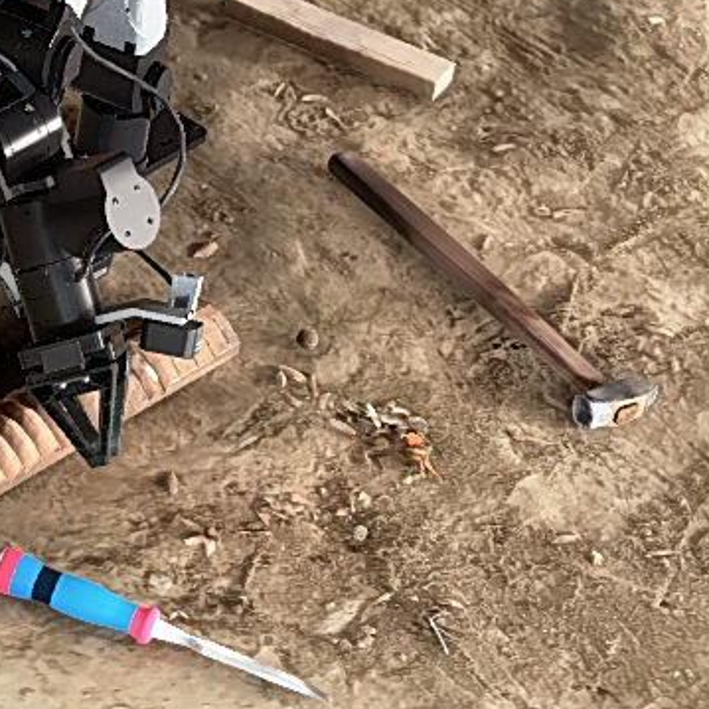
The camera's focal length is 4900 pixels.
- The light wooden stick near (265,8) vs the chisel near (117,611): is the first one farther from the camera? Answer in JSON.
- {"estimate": true}
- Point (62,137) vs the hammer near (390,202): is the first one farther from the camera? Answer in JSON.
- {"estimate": false}
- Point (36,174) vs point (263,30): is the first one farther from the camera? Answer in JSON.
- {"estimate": false}
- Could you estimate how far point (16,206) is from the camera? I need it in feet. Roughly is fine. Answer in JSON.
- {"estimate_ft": 12}
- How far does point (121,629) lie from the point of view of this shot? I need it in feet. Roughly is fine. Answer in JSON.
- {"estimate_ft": 12}
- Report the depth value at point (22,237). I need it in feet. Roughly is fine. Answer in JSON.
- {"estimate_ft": 12}
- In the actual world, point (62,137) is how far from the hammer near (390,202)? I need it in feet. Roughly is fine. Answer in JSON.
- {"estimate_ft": 2}
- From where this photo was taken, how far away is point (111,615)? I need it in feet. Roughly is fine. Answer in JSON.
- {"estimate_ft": 12}
